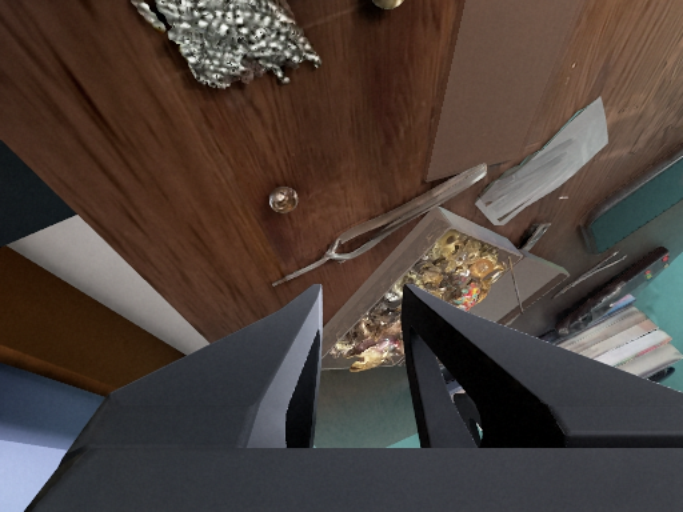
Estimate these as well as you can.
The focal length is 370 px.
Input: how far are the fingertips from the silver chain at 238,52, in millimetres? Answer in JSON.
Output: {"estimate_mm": 82}
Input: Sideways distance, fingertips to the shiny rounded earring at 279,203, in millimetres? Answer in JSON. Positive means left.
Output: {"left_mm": 31}
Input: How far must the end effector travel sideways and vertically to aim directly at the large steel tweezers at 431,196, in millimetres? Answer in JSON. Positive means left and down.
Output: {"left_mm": -38, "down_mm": -9}
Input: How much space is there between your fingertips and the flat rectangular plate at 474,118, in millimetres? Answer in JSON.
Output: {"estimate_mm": 97}
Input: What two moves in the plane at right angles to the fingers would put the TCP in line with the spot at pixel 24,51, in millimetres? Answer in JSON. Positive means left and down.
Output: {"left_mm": 86, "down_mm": -70}
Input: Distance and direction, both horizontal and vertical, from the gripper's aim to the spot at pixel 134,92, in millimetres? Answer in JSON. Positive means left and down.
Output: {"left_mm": 67, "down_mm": -60}
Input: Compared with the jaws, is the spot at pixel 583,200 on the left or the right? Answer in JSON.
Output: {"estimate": "right"}
